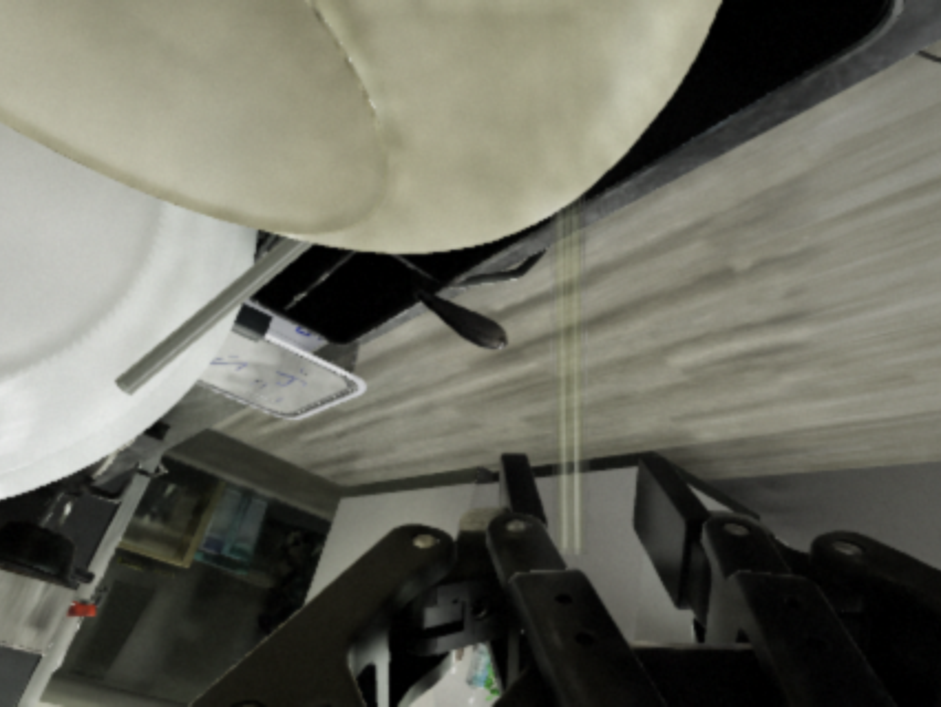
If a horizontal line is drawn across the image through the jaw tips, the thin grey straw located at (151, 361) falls above it.
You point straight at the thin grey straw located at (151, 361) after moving 14.3 centimetres to the left and 2.1 centimetres up.
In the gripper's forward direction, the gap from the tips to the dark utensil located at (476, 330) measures 6.3 centimetres.
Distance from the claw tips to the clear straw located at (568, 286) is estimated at 5.8 centimetres.
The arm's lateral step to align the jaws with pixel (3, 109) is 14.7 centimetres to the left.
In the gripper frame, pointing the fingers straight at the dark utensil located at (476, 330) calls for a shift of 2.7 centimetres to the left and 3.1 centimetres up.
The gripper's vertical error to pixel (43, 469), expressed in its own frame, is 1.8 centimetres down.
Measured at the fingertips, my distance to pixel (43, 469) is 19.0 centimetres.
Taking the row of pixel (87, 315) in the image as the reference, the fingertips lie below it.
